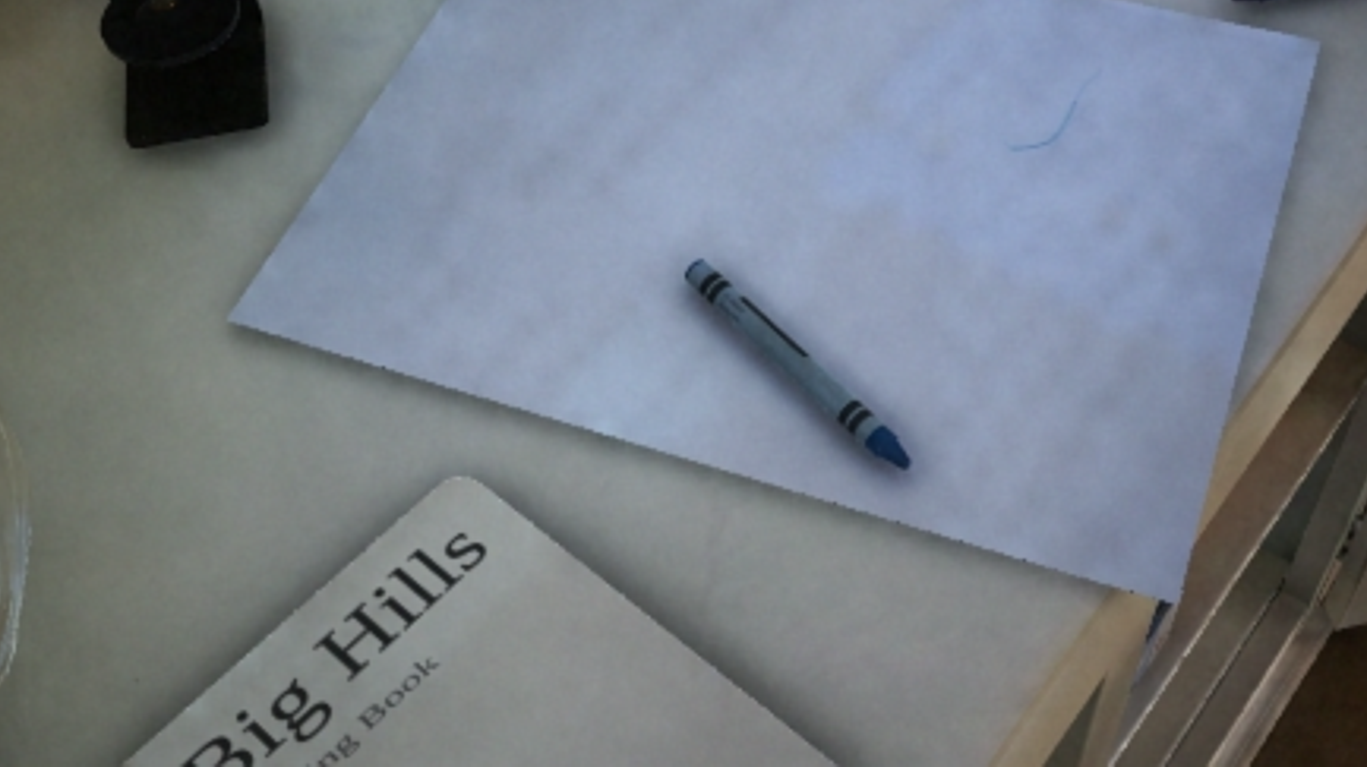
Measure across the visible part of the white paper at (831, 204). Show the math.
True size ≈ 27.8 cm
Edge pixels: (392, 79), (1249, 324)
Size in pixels = √((1249 − 392)² + (324 − 79)²) = 891 px
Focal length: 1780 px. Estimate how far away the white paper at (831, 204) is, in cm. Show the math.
Depth = focal length × true size ÷ size in pixels = 1780 × 27.8 ÷ 891 = 55.5 cm
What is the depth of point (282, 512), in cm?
48.5
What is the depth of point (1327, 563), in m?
1.480
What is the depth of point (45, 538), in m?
0.485
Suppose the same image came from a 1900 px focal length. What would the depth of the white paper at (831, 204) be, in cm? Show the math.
Depth = focal length × true size ÷ size in pixels = 1900 × 27.8 ÷ 891 = 59.3 cm
